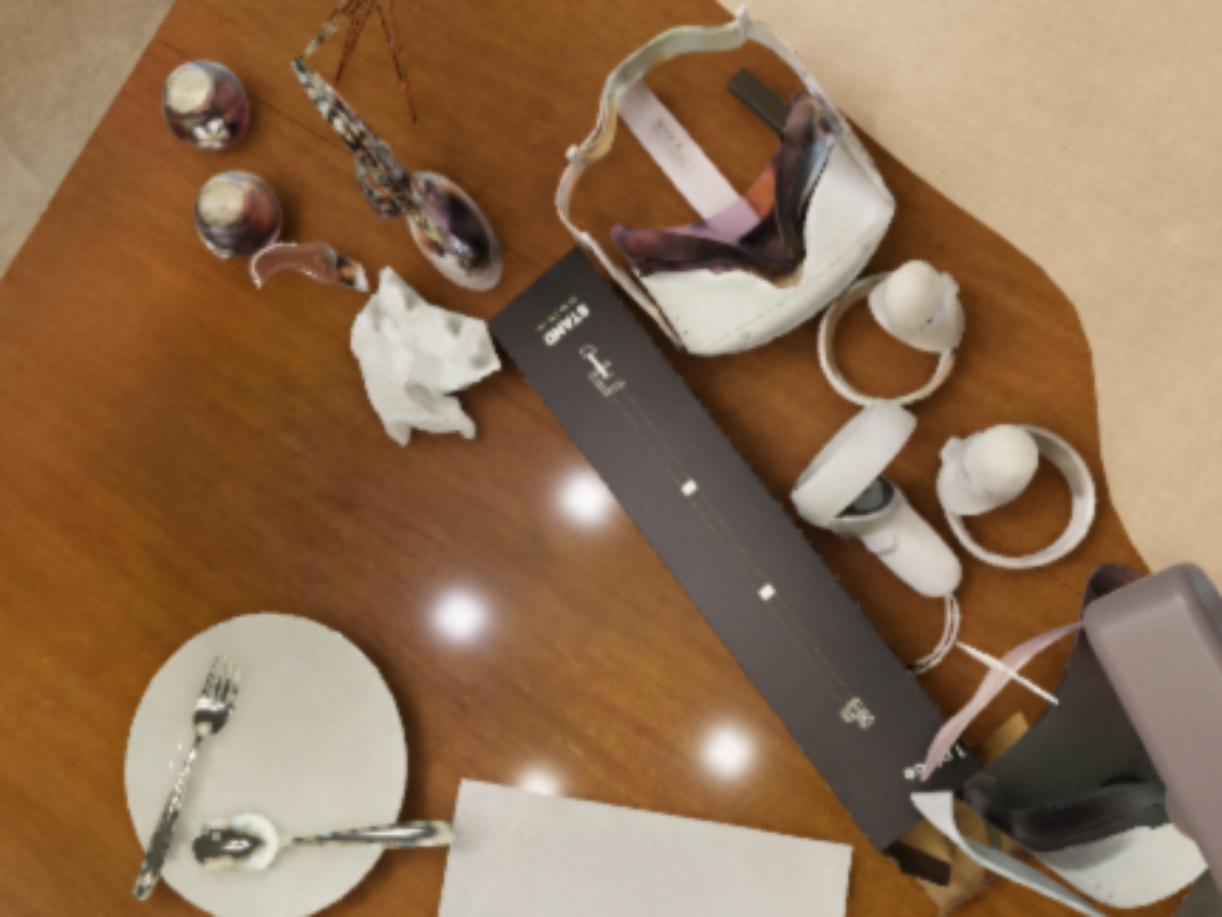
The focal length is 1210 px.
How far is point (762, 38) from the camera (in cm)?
81.0
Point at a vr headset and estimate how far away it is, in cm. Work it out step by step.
Position in the image: (796, 239)
Edge pixels: (614, 68), (830, 302)
Size in pixels = sqrt((830 - 614)^2 + (302 - 68)^2) = 318 px
Physical size: about 21.7 cm
Depth = focal length * physical size / size in pixels = 1210 * 21.7 / 318 = 82.6 cm
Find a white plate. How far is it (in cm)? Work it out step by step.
Position in the image: (309, 745)
Edge pixels: (197, 905), (334, 631)
Size in pixels = sqrt((334 - 197)^2 + (905 - 631)^2) = 306 px
Physical size: about 22.0 cm
Depth = focal length * physical size / size in pixels = 1210 * 22.0 / 306 = 87.0 cm
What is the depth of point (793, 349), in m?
0.861
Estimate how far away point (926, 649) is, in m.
0.818
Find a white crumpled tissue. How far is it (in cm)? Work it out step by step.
Position in the image: (400, 346)
Edge pixels: (384, 427), (451, 311)
Size in pixels = sqrt((451 - 384)^2 + (427 - 311)^2) = 134 px
Physical size: about 10.4 cm
Depth = focal length * physical size / size in pixels = 1210 * 10.4 / 134 = 93.9 cm
